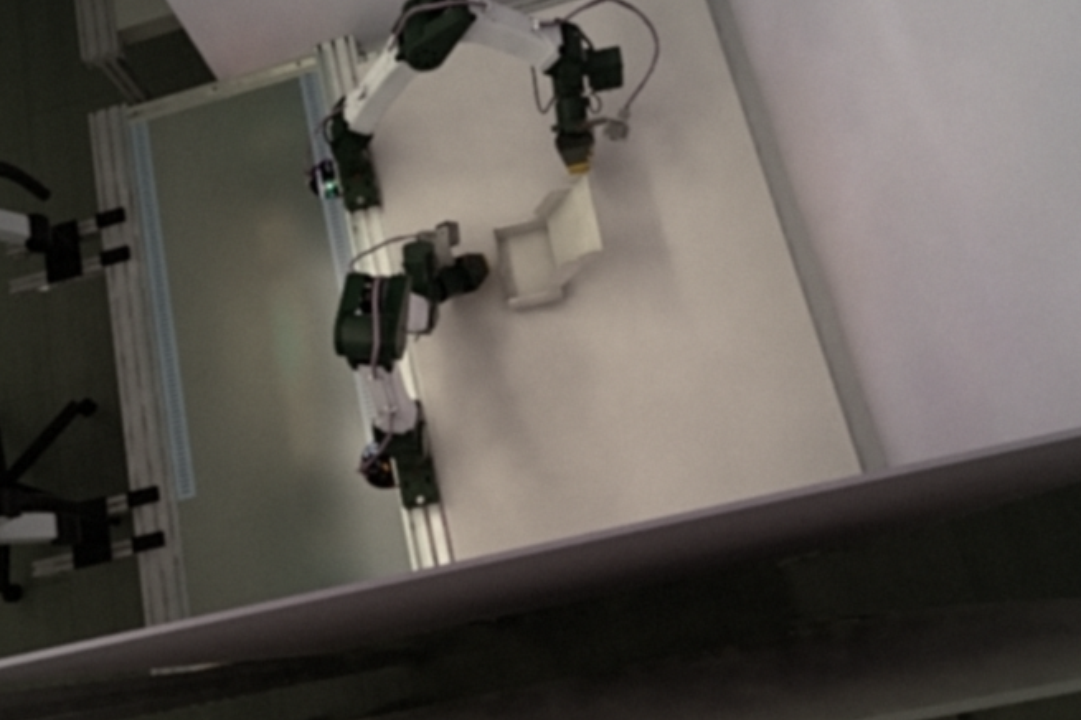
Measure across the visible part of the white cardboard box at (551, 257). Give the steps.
True size ≈ 17.3 cm
Endpoints: (539, 203), (560, 298)
Size in pixels = sqrt((560 - 539)^2 + (298 - 203)^2) = 97 px
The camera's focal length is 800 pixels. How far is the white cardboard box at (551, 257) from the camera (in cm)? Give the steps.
Depth = focal length * true size / size in pixels = 800 * 17.3 / 97 = 142.7 cm
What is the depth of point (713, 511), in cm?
48.6
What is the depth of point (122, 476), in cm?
240.8
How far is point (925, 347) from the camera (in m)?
1.15
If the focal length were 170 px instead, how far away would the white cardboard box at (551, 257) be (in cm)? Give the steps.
Depth = focal length * true size / size in pixels = 170 * 17.3 / 97 = 30.3 cm
